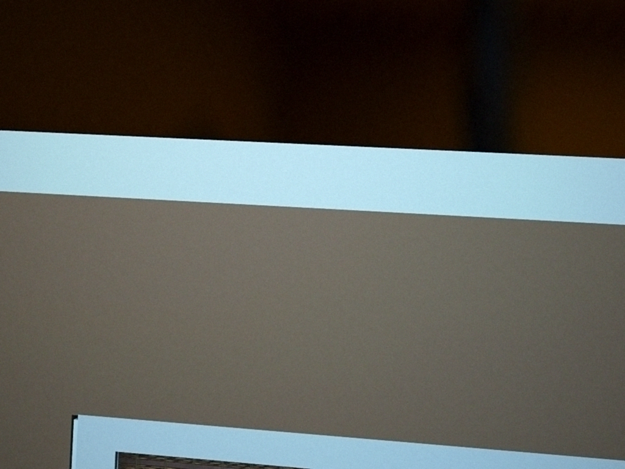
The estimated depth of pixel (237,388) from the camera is 1.67 meters.
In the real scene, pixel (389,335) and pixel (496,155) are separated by 0.33 meters, point to point.
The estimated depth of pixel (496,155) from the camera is 1.61 meters.
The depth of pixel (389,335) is 1.64 meters.
